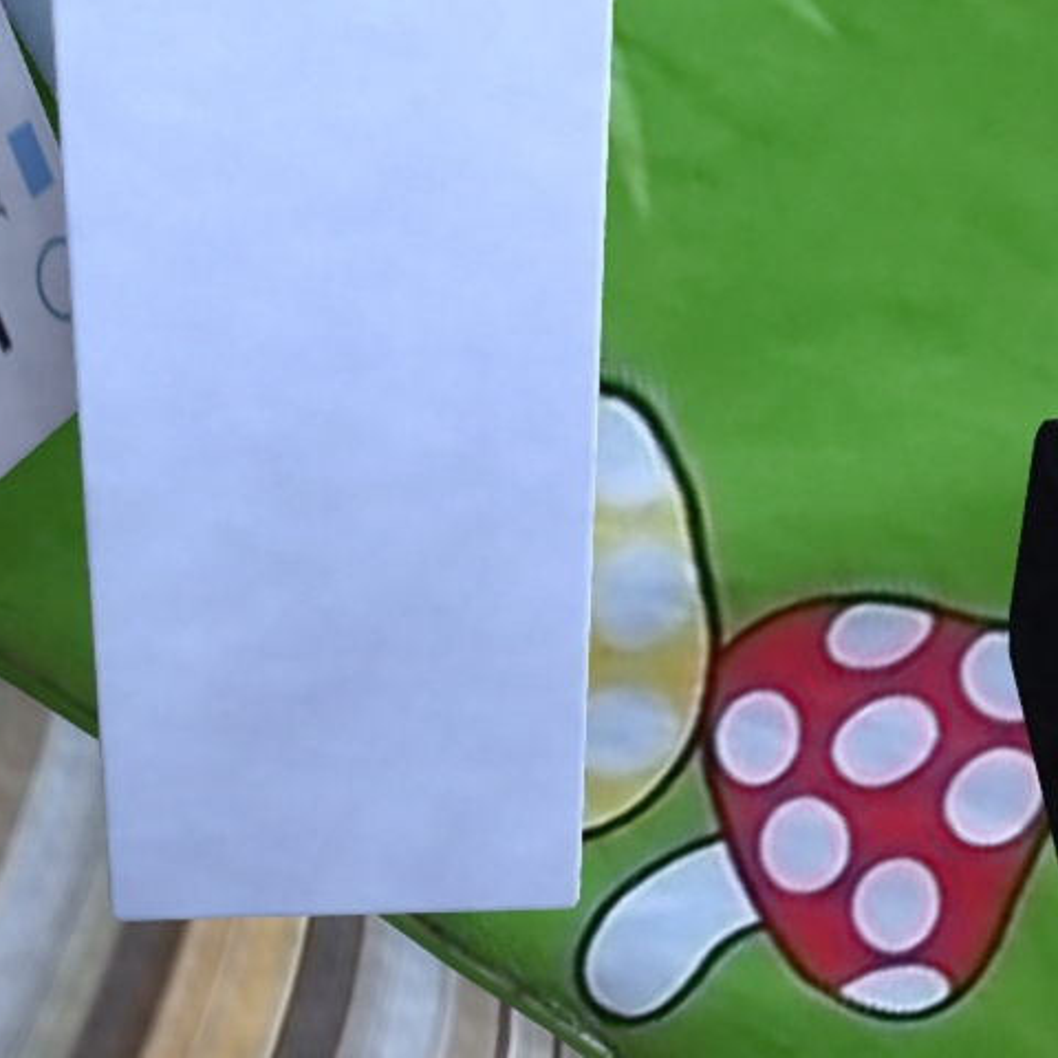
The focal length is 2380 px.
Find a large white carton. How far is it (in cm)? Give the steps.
Position in the image: (349, 437)
Edges: (64, 233), (603, 222)
Apparent size = √((603 − 64)² + (233 − 222)²) = 539 px
Physical size ≈ 3.3 cm
Depth = focal length × physical size ÷ apparent size = 2380 × 3.3 ÷ 539 = 14.6 cm
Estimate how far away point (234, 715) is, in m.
0.160
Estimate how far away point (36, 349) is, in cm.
20.6
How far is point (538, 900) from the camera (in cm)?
16.7
